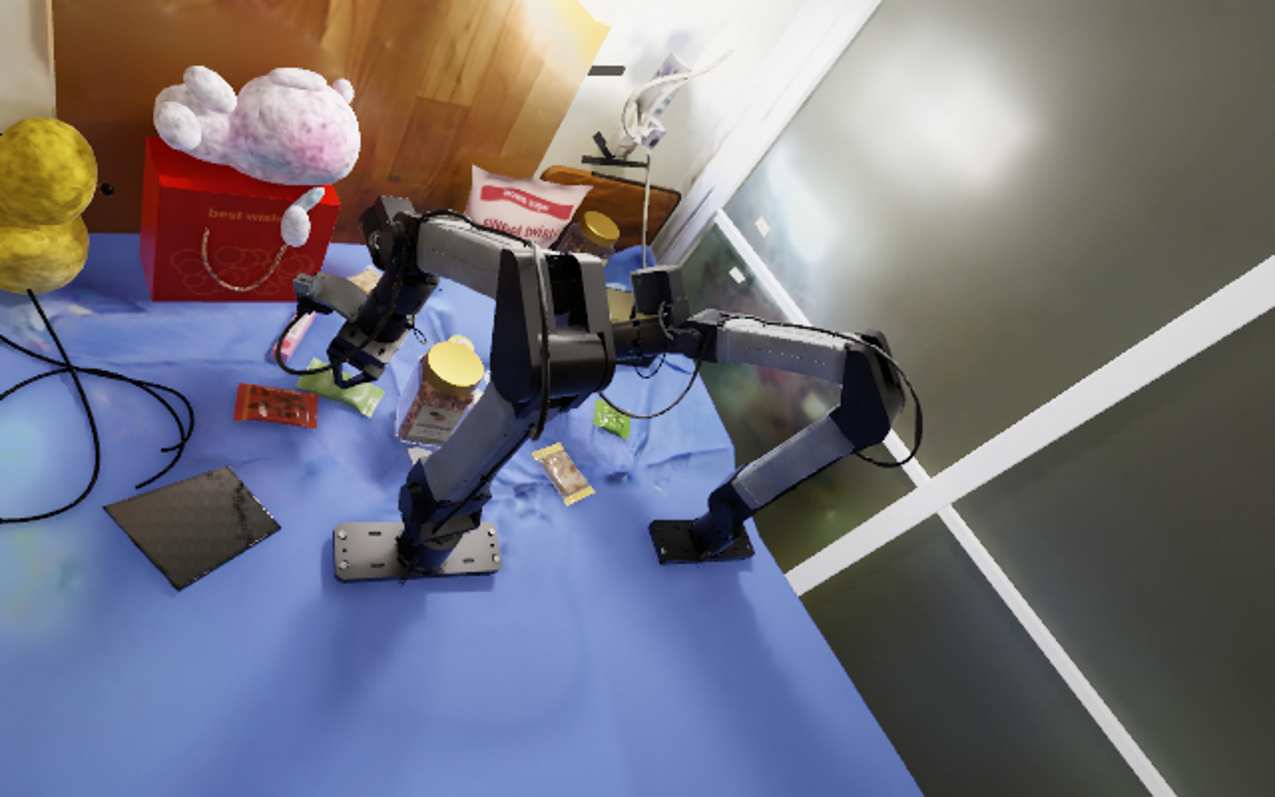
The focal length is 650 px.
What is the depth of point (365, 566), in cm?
75.1
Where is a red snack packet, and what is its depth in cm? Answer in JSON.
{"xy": [250, 409], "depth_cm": 80.4}
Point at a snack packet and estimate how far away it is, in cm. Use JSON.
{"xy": [548, 465], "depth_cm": 99.6}
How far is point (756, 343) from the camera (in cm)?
87.0
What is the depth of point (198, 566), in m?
0.674
